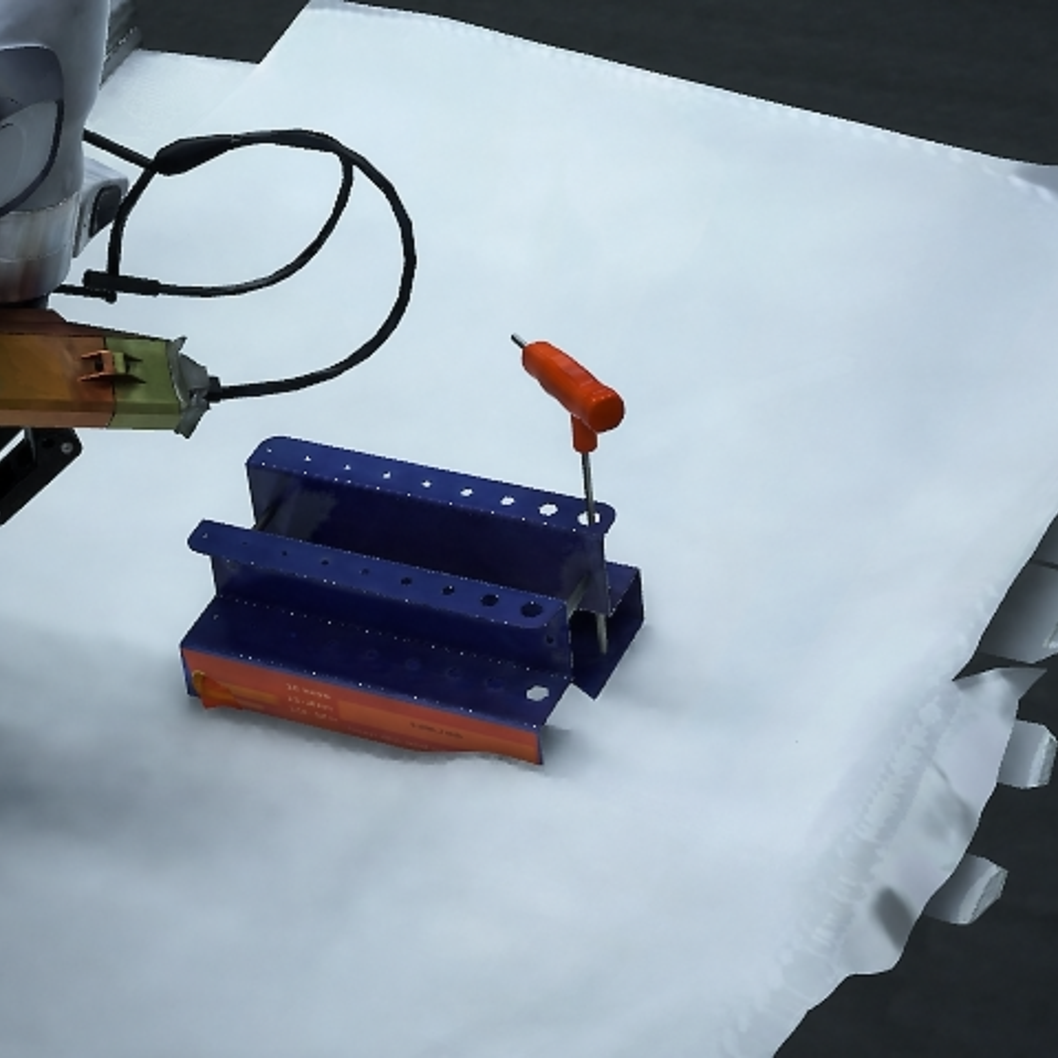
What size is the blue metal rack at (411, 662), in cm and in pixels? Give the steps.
Physical size ≈ 20.5 cm
Opposite edges: (211, 565), (627, 649)
Size in the image = √((627 − 211)² + (649 − 565)²) = 424 px
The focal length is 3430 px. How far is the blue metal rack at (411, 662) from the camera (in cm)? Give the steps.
Depth = focal length × physical size ÷ size in the image = 3430 × 20.5 ÷ 424 = 165.8 cm
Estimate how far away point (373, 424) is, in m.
1.823
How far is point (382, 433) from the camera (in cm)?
181.6
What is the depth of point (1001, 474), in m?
1.720
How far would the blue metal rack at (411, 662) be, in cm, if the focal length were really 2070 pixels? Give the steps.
Depth = focal length × physical size ÷ size in the image = 2070 × 20.5 ÷ 424 = 100.1 cm
